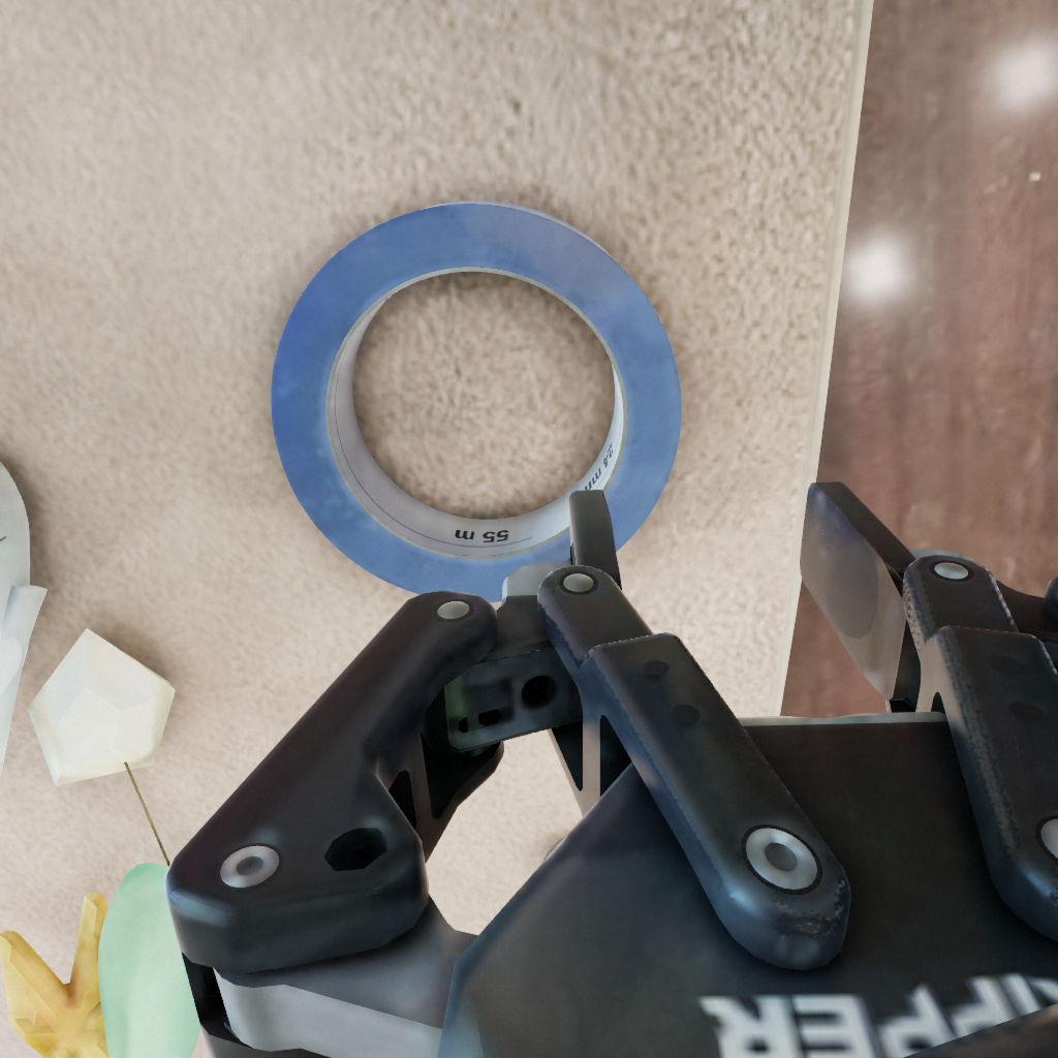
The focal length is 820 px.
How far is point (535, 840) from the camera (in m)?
0.315
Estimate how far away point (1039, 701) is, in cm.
8.7
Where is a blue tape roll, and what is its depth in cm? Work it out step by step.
Location: (313, 360)
Opposite edges: (287, 479), (659, 317)
Apparent size = sqrt((659 - 287)**2 + (479 - 317)**2) = 406 px
Real size ~ 10.8 cm
Depth = focal length * real size / apparent size = 820 * 10.8 / 406 = 21.8 cm
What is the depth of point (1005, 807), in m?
0.074
